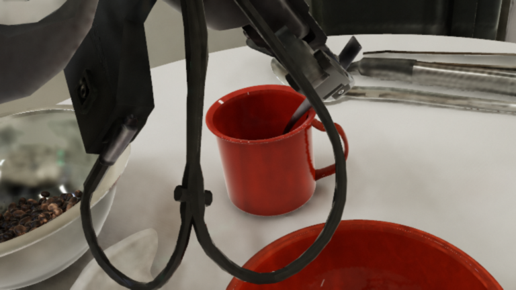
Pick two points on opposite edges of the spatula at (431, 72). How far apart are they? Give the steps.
Real size ≈ 2.5 cm
Edge pixels: (430, 85), (433, 62)
Size in the image = √((433 - 430)² + (85 - 62)²) = 23 px
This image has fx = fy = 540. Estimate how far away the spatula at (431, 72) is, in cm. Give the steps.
Distance from the camera = focal length · real size / size in the image = 540 · 2.5 / 23 = 58.7 cm
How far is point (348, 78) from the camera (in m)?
0.331
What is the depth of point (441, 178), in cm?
46.8
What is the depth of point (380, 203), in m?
0.450
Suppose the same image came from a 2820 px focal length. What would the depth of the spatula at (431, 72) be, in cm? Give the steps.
Distance from the camera = focal length · real size / size in the image = 2820 · 2.5 / 23 = 306.5 cm
